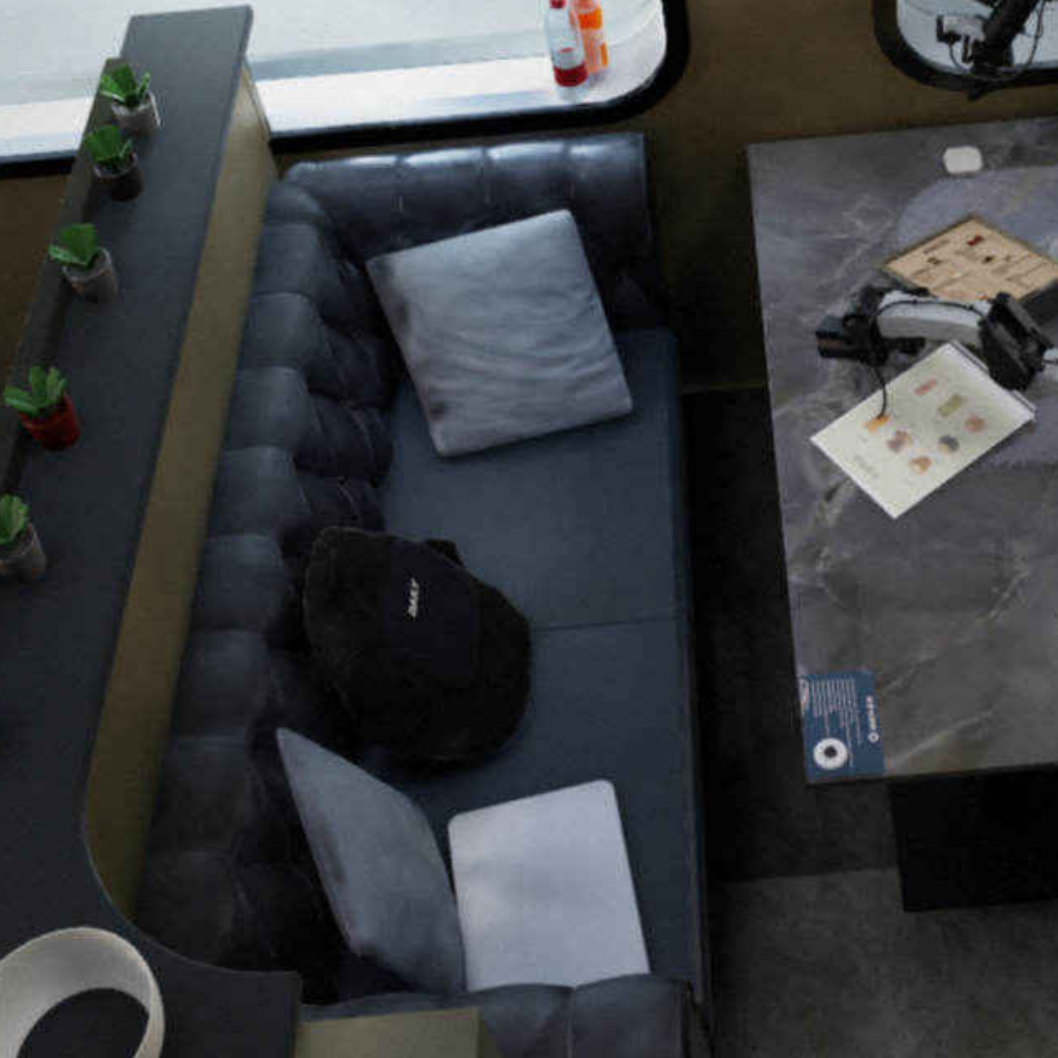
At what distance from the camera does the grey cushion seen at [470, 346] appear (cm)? The grey cushion seen at [470, 346] sits about 320 cm away.
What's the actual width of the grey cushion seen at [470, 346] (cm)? It's about 38 cm across.
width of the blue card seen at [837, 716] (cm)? Just about 11 cm.
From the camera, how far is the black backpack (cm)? Approximately 269 cm.
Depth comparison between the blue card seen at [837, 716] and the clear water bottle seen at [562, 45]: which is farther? The clear water bottle, I'd say.
